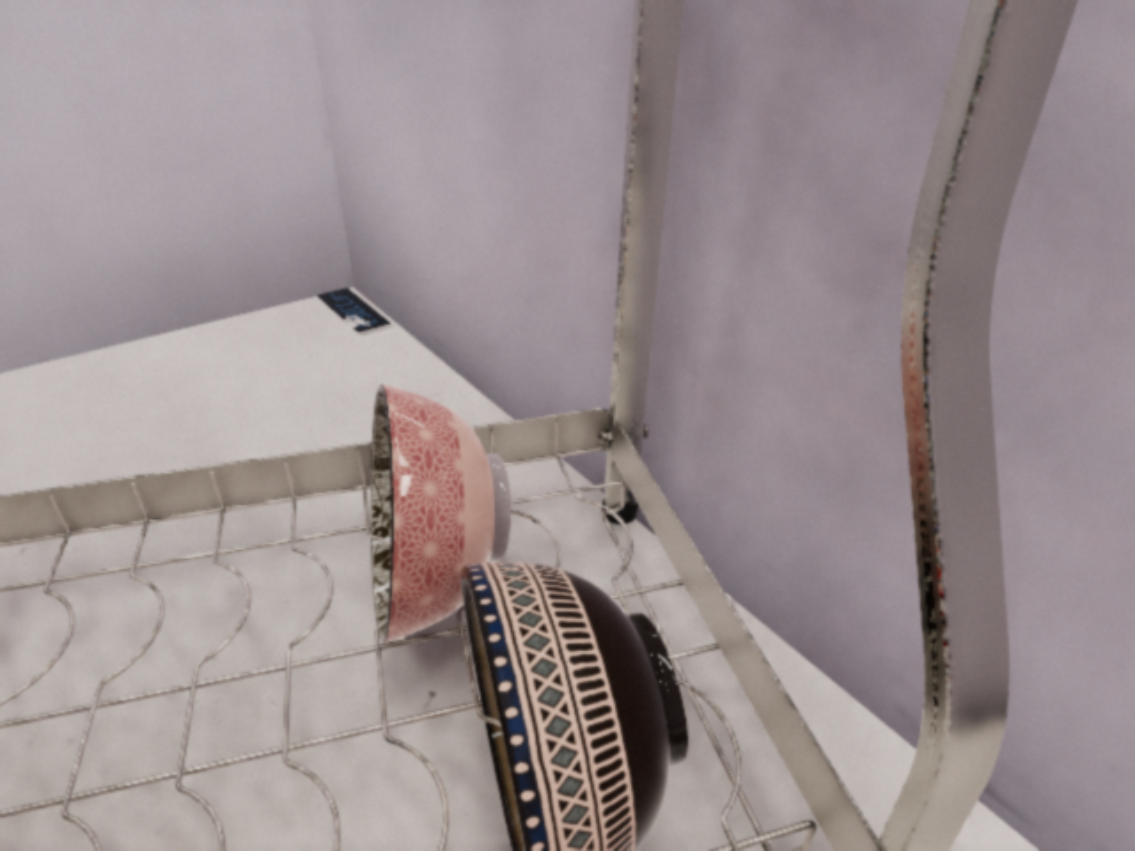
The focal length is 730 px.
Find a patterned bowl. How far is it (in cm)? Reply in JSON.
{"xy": [461, 516], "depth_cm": 30.1}
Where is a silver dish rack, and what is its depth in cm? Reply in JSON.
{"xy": [965, 213], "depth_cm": 17.0}
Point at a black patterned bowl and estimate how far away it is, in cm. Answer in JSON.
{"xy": [577, 724], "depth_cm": 20.4}
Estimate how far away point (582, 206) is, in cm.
46.7
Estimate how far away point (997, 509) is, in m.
0.188
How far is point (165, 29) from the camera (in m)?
0.656
